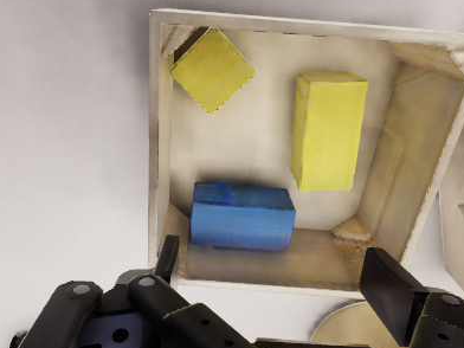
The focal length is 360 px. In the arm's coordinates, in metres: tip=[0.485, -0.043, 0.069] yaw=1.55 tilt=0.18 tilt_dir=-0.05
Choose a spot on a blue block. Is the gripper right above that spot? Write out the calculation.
Blue block: pixel (275, 210)
Spot straight below the gripper: (257, 208)
Gap right in the picture ≈ 0.010 m
Gap up in the picture ≈ -0.001 m
Picture right, in the arm's axes = (cos(yaw), sin(yaw)) = (cos(1.55), sin(1.55)) = (0.021, 1.000)
Picture up, in the arm's axes = (-sin(yaw), cos(yaw)) = (-1.000, 0.021)
Move = gap right · picture right + gap up · picture up = 0.010 · (0.021, 1.000) + (-0.001) · (-1.000, 0.021) = (0.001, 0.010) m
New position = tip + move = (0.485, -0.043) + (0.001, 0.010) = (0.486, -0.033) m
Distance to move = √(0.001² + 0.010²) = 0.010 m
Lined up (within 0.02 m)? 0.010 < 0.02, so yes
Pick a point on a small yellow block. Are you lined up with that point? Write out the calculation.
Small yellow block: pixel (227, 66)
Spot straight below the gripper: (257, 208)
Gap right in the picture ≈ -0.024 m
Gap up in the picture ≈ 0.076 m
Picture right, in the arm's axes = (cos(yaw), sin(yaw)) = (cos(1.55), sin(1.55)) = (0.021, 1.000)
Picture up, in the arm's axes = (-sin(yaw), cos(yaw)) = (-1.000, 0.021)
Move = gap right · picture right + gap up · picture up = -0.024 · (0.021, 1.000) + 0.076 · (-1.000, 0.021) = (-0.077, -0.022) m
New position = tip + move = (0.485, -0.043) + (-0.077, -0.022) = (0.408, -0.065) m
Distance to move = √((-0.077)² + (-0.022)²) = 0.080 m
Lined up (within 0.02 m)? 0.080 ≥ 0.02, so no
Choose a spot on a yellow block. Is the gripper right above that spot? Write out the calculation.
Yellow block: pixel (317, 123)
Spot straight below the gripper: (257, 208)
Gap right in the picture ≈ 0.024 m
Gap up in the picture ≈ 0.051 m
Picture right, in the arm's axes = (cos(yaw), sin(yaw)) = (cos(1.55), sin(1.55)) = (0.021, 1.000)
Picture up, in the arm's axes = (-sin(yaw), cos(yaw)) = (-1.000, 0.021)
Move = gap right · picture right + gap up · picture up = 0.024 · (0.021, 1.000) + 0.051 · (-1.000, 0.021) = (-0.050, 0.025) m
New position = tip + move = (0.485, -0.043) + (-0.050, 0.025) = (0.435, -0.018) m
Distance to move = √((-0.050)² + 0.025²) = 0.056 m
Lined up (within 0.02 m)? 0.056 ≥ 0.02, so no
